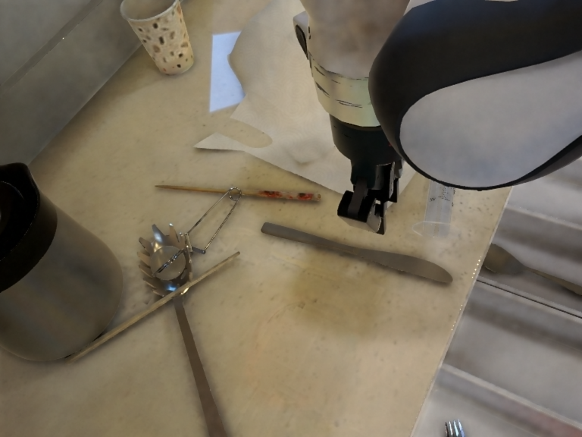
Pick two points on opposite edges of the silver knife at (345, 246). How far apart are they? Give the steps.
Real span ~ 22.3 cm
Opposite edges: (263, 224), (451, 276)
Apparent span = sqrt((451 - 263)**2 + (276 - 224)**2) = 195 px
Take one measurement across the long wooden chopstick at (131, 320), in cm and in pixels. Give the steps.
Real span ~ 22.6 cm
Opposite edges: (65, 362), (240, 253)
Apparent span = sqrt((240 - 65)**2 + (362 - 253)**2) = 206 px
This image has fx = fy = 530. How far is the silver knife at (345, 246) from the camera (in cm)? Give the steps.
Depth = focal length * real span / apparent span = 530 * 22.3 / 195 = 60.6 cm
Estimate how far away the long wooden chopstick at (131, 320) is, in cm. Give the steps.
Depth = focal length * real span / apparent span = 530 * 22.6 / 206 = 58.1 cm
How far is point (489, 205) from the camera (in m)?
0.604
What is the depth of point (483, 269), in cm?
73.6
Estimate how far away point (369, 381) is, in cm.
51.9
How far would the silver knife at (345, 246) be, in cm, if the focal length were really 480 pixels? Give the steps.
Depth = focal length * real span / apparent span = 480 * 22.3 / 195 = 54.9 cm
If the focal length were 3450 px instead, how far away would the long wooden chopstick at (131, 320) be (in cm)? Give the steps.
Depth = focal length * real span / apparent span = 3450 * 22.6 / 206 = 378.5 cm
